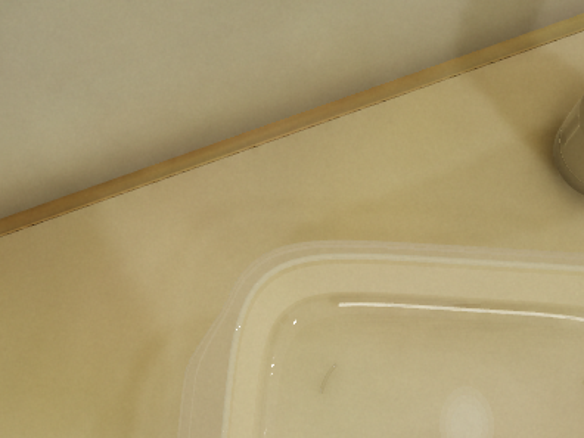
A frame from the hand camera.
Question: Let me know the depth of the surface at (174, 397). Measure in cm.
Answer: about 25.5 centimeters

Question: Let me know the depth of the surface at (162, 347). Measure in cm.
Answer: about 25.9 centimeters

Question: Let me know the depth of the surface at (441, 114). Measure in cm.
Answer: about 27.3 centimeters

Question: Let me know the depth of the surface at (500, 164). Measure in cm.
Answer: about 26.7 centimeters

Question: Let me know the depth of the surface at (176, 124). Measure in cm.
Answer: about 25.3 centimeters

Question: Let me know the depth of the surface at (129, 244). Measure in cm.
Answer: about 26.9 centimeters

